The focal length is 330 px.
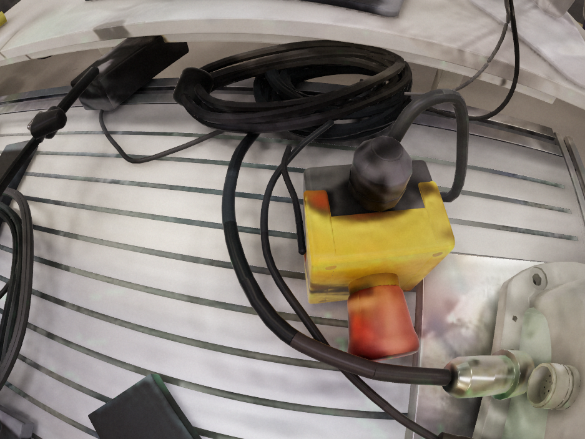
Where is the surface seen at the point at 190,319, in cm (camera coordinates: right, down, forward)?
(-7.1, 6.9, 21.0)

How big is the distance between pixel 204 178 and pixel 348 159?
0.122 m

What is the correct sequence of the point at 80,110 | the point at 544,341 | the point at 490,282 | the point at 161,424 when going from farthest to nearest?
1. the point at 80,110
2. the point at 490,282
3. the point at 161,424
4. the point at 544,341

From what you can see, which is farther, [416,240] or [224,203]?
[224,203]

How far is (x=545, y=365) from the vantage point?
111 millimetres

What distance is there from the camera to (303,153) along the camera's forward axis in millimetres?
273

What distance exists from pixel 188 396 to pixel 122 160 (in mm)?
218

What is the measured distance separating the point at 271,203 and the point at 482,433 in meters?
0.215

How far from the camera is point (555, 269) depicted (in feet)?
0.578

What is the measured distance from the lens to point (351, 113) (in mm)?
250

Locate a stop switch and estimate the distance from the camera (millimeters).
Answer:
(358, 220), 150 millimeters

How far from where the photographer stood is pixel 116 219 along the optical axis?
249 millimetres

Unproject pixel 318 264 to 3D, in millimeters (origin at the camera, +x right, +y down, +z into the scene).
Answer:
(12, 20, 143)

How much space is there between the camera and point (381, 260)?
0.480 ft

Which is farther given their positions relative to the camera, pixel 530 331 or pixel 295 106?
pixel 295 106

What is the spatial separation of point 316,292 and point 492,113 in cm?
21.6

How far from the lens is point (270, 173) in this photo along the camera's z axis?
26.5cm

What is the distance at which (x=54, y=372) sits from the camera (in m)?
0.187
